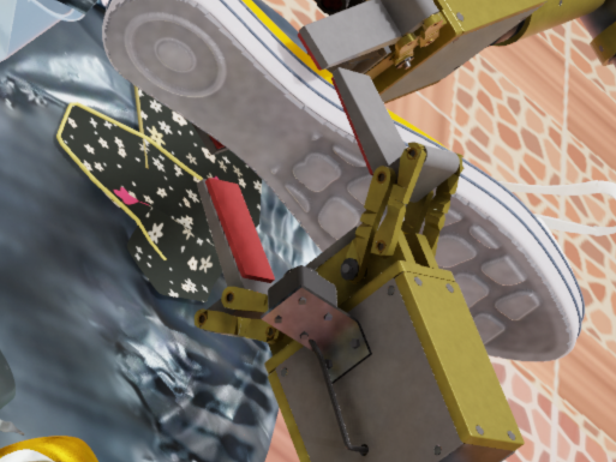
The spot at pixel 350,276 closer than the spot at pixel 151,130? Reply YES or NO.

YES

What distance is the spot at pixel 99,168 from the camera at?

1.90 metres

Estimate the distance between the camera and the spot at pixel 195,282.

1.91 metres

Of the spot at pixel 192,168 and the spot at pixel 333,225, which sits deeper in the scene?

the spot at pixel 192,168

